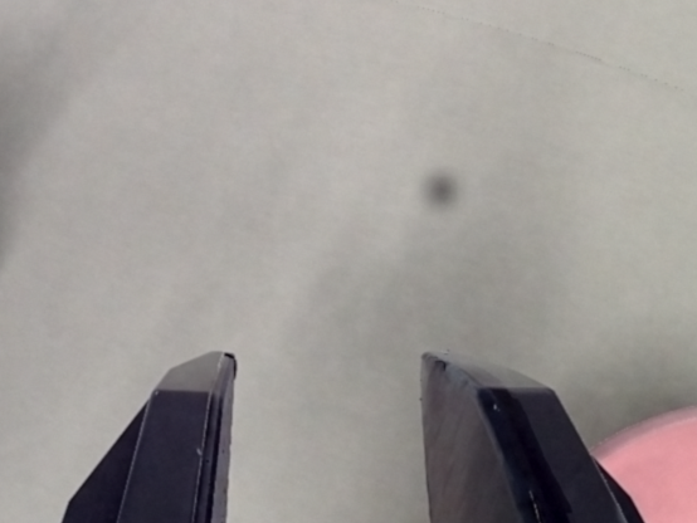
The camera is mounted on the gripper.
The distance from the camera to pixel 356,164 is 224 millimetres.
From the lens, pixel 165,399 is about 69 millimetres away.
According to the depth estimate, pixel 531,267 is 203 millimetres from the camera.
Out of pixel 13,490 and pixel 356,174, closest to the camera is pixel 13,490.
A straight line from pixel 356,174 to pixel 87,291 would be 100 millimetres long.
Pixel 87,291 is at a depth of 207 millimetres.
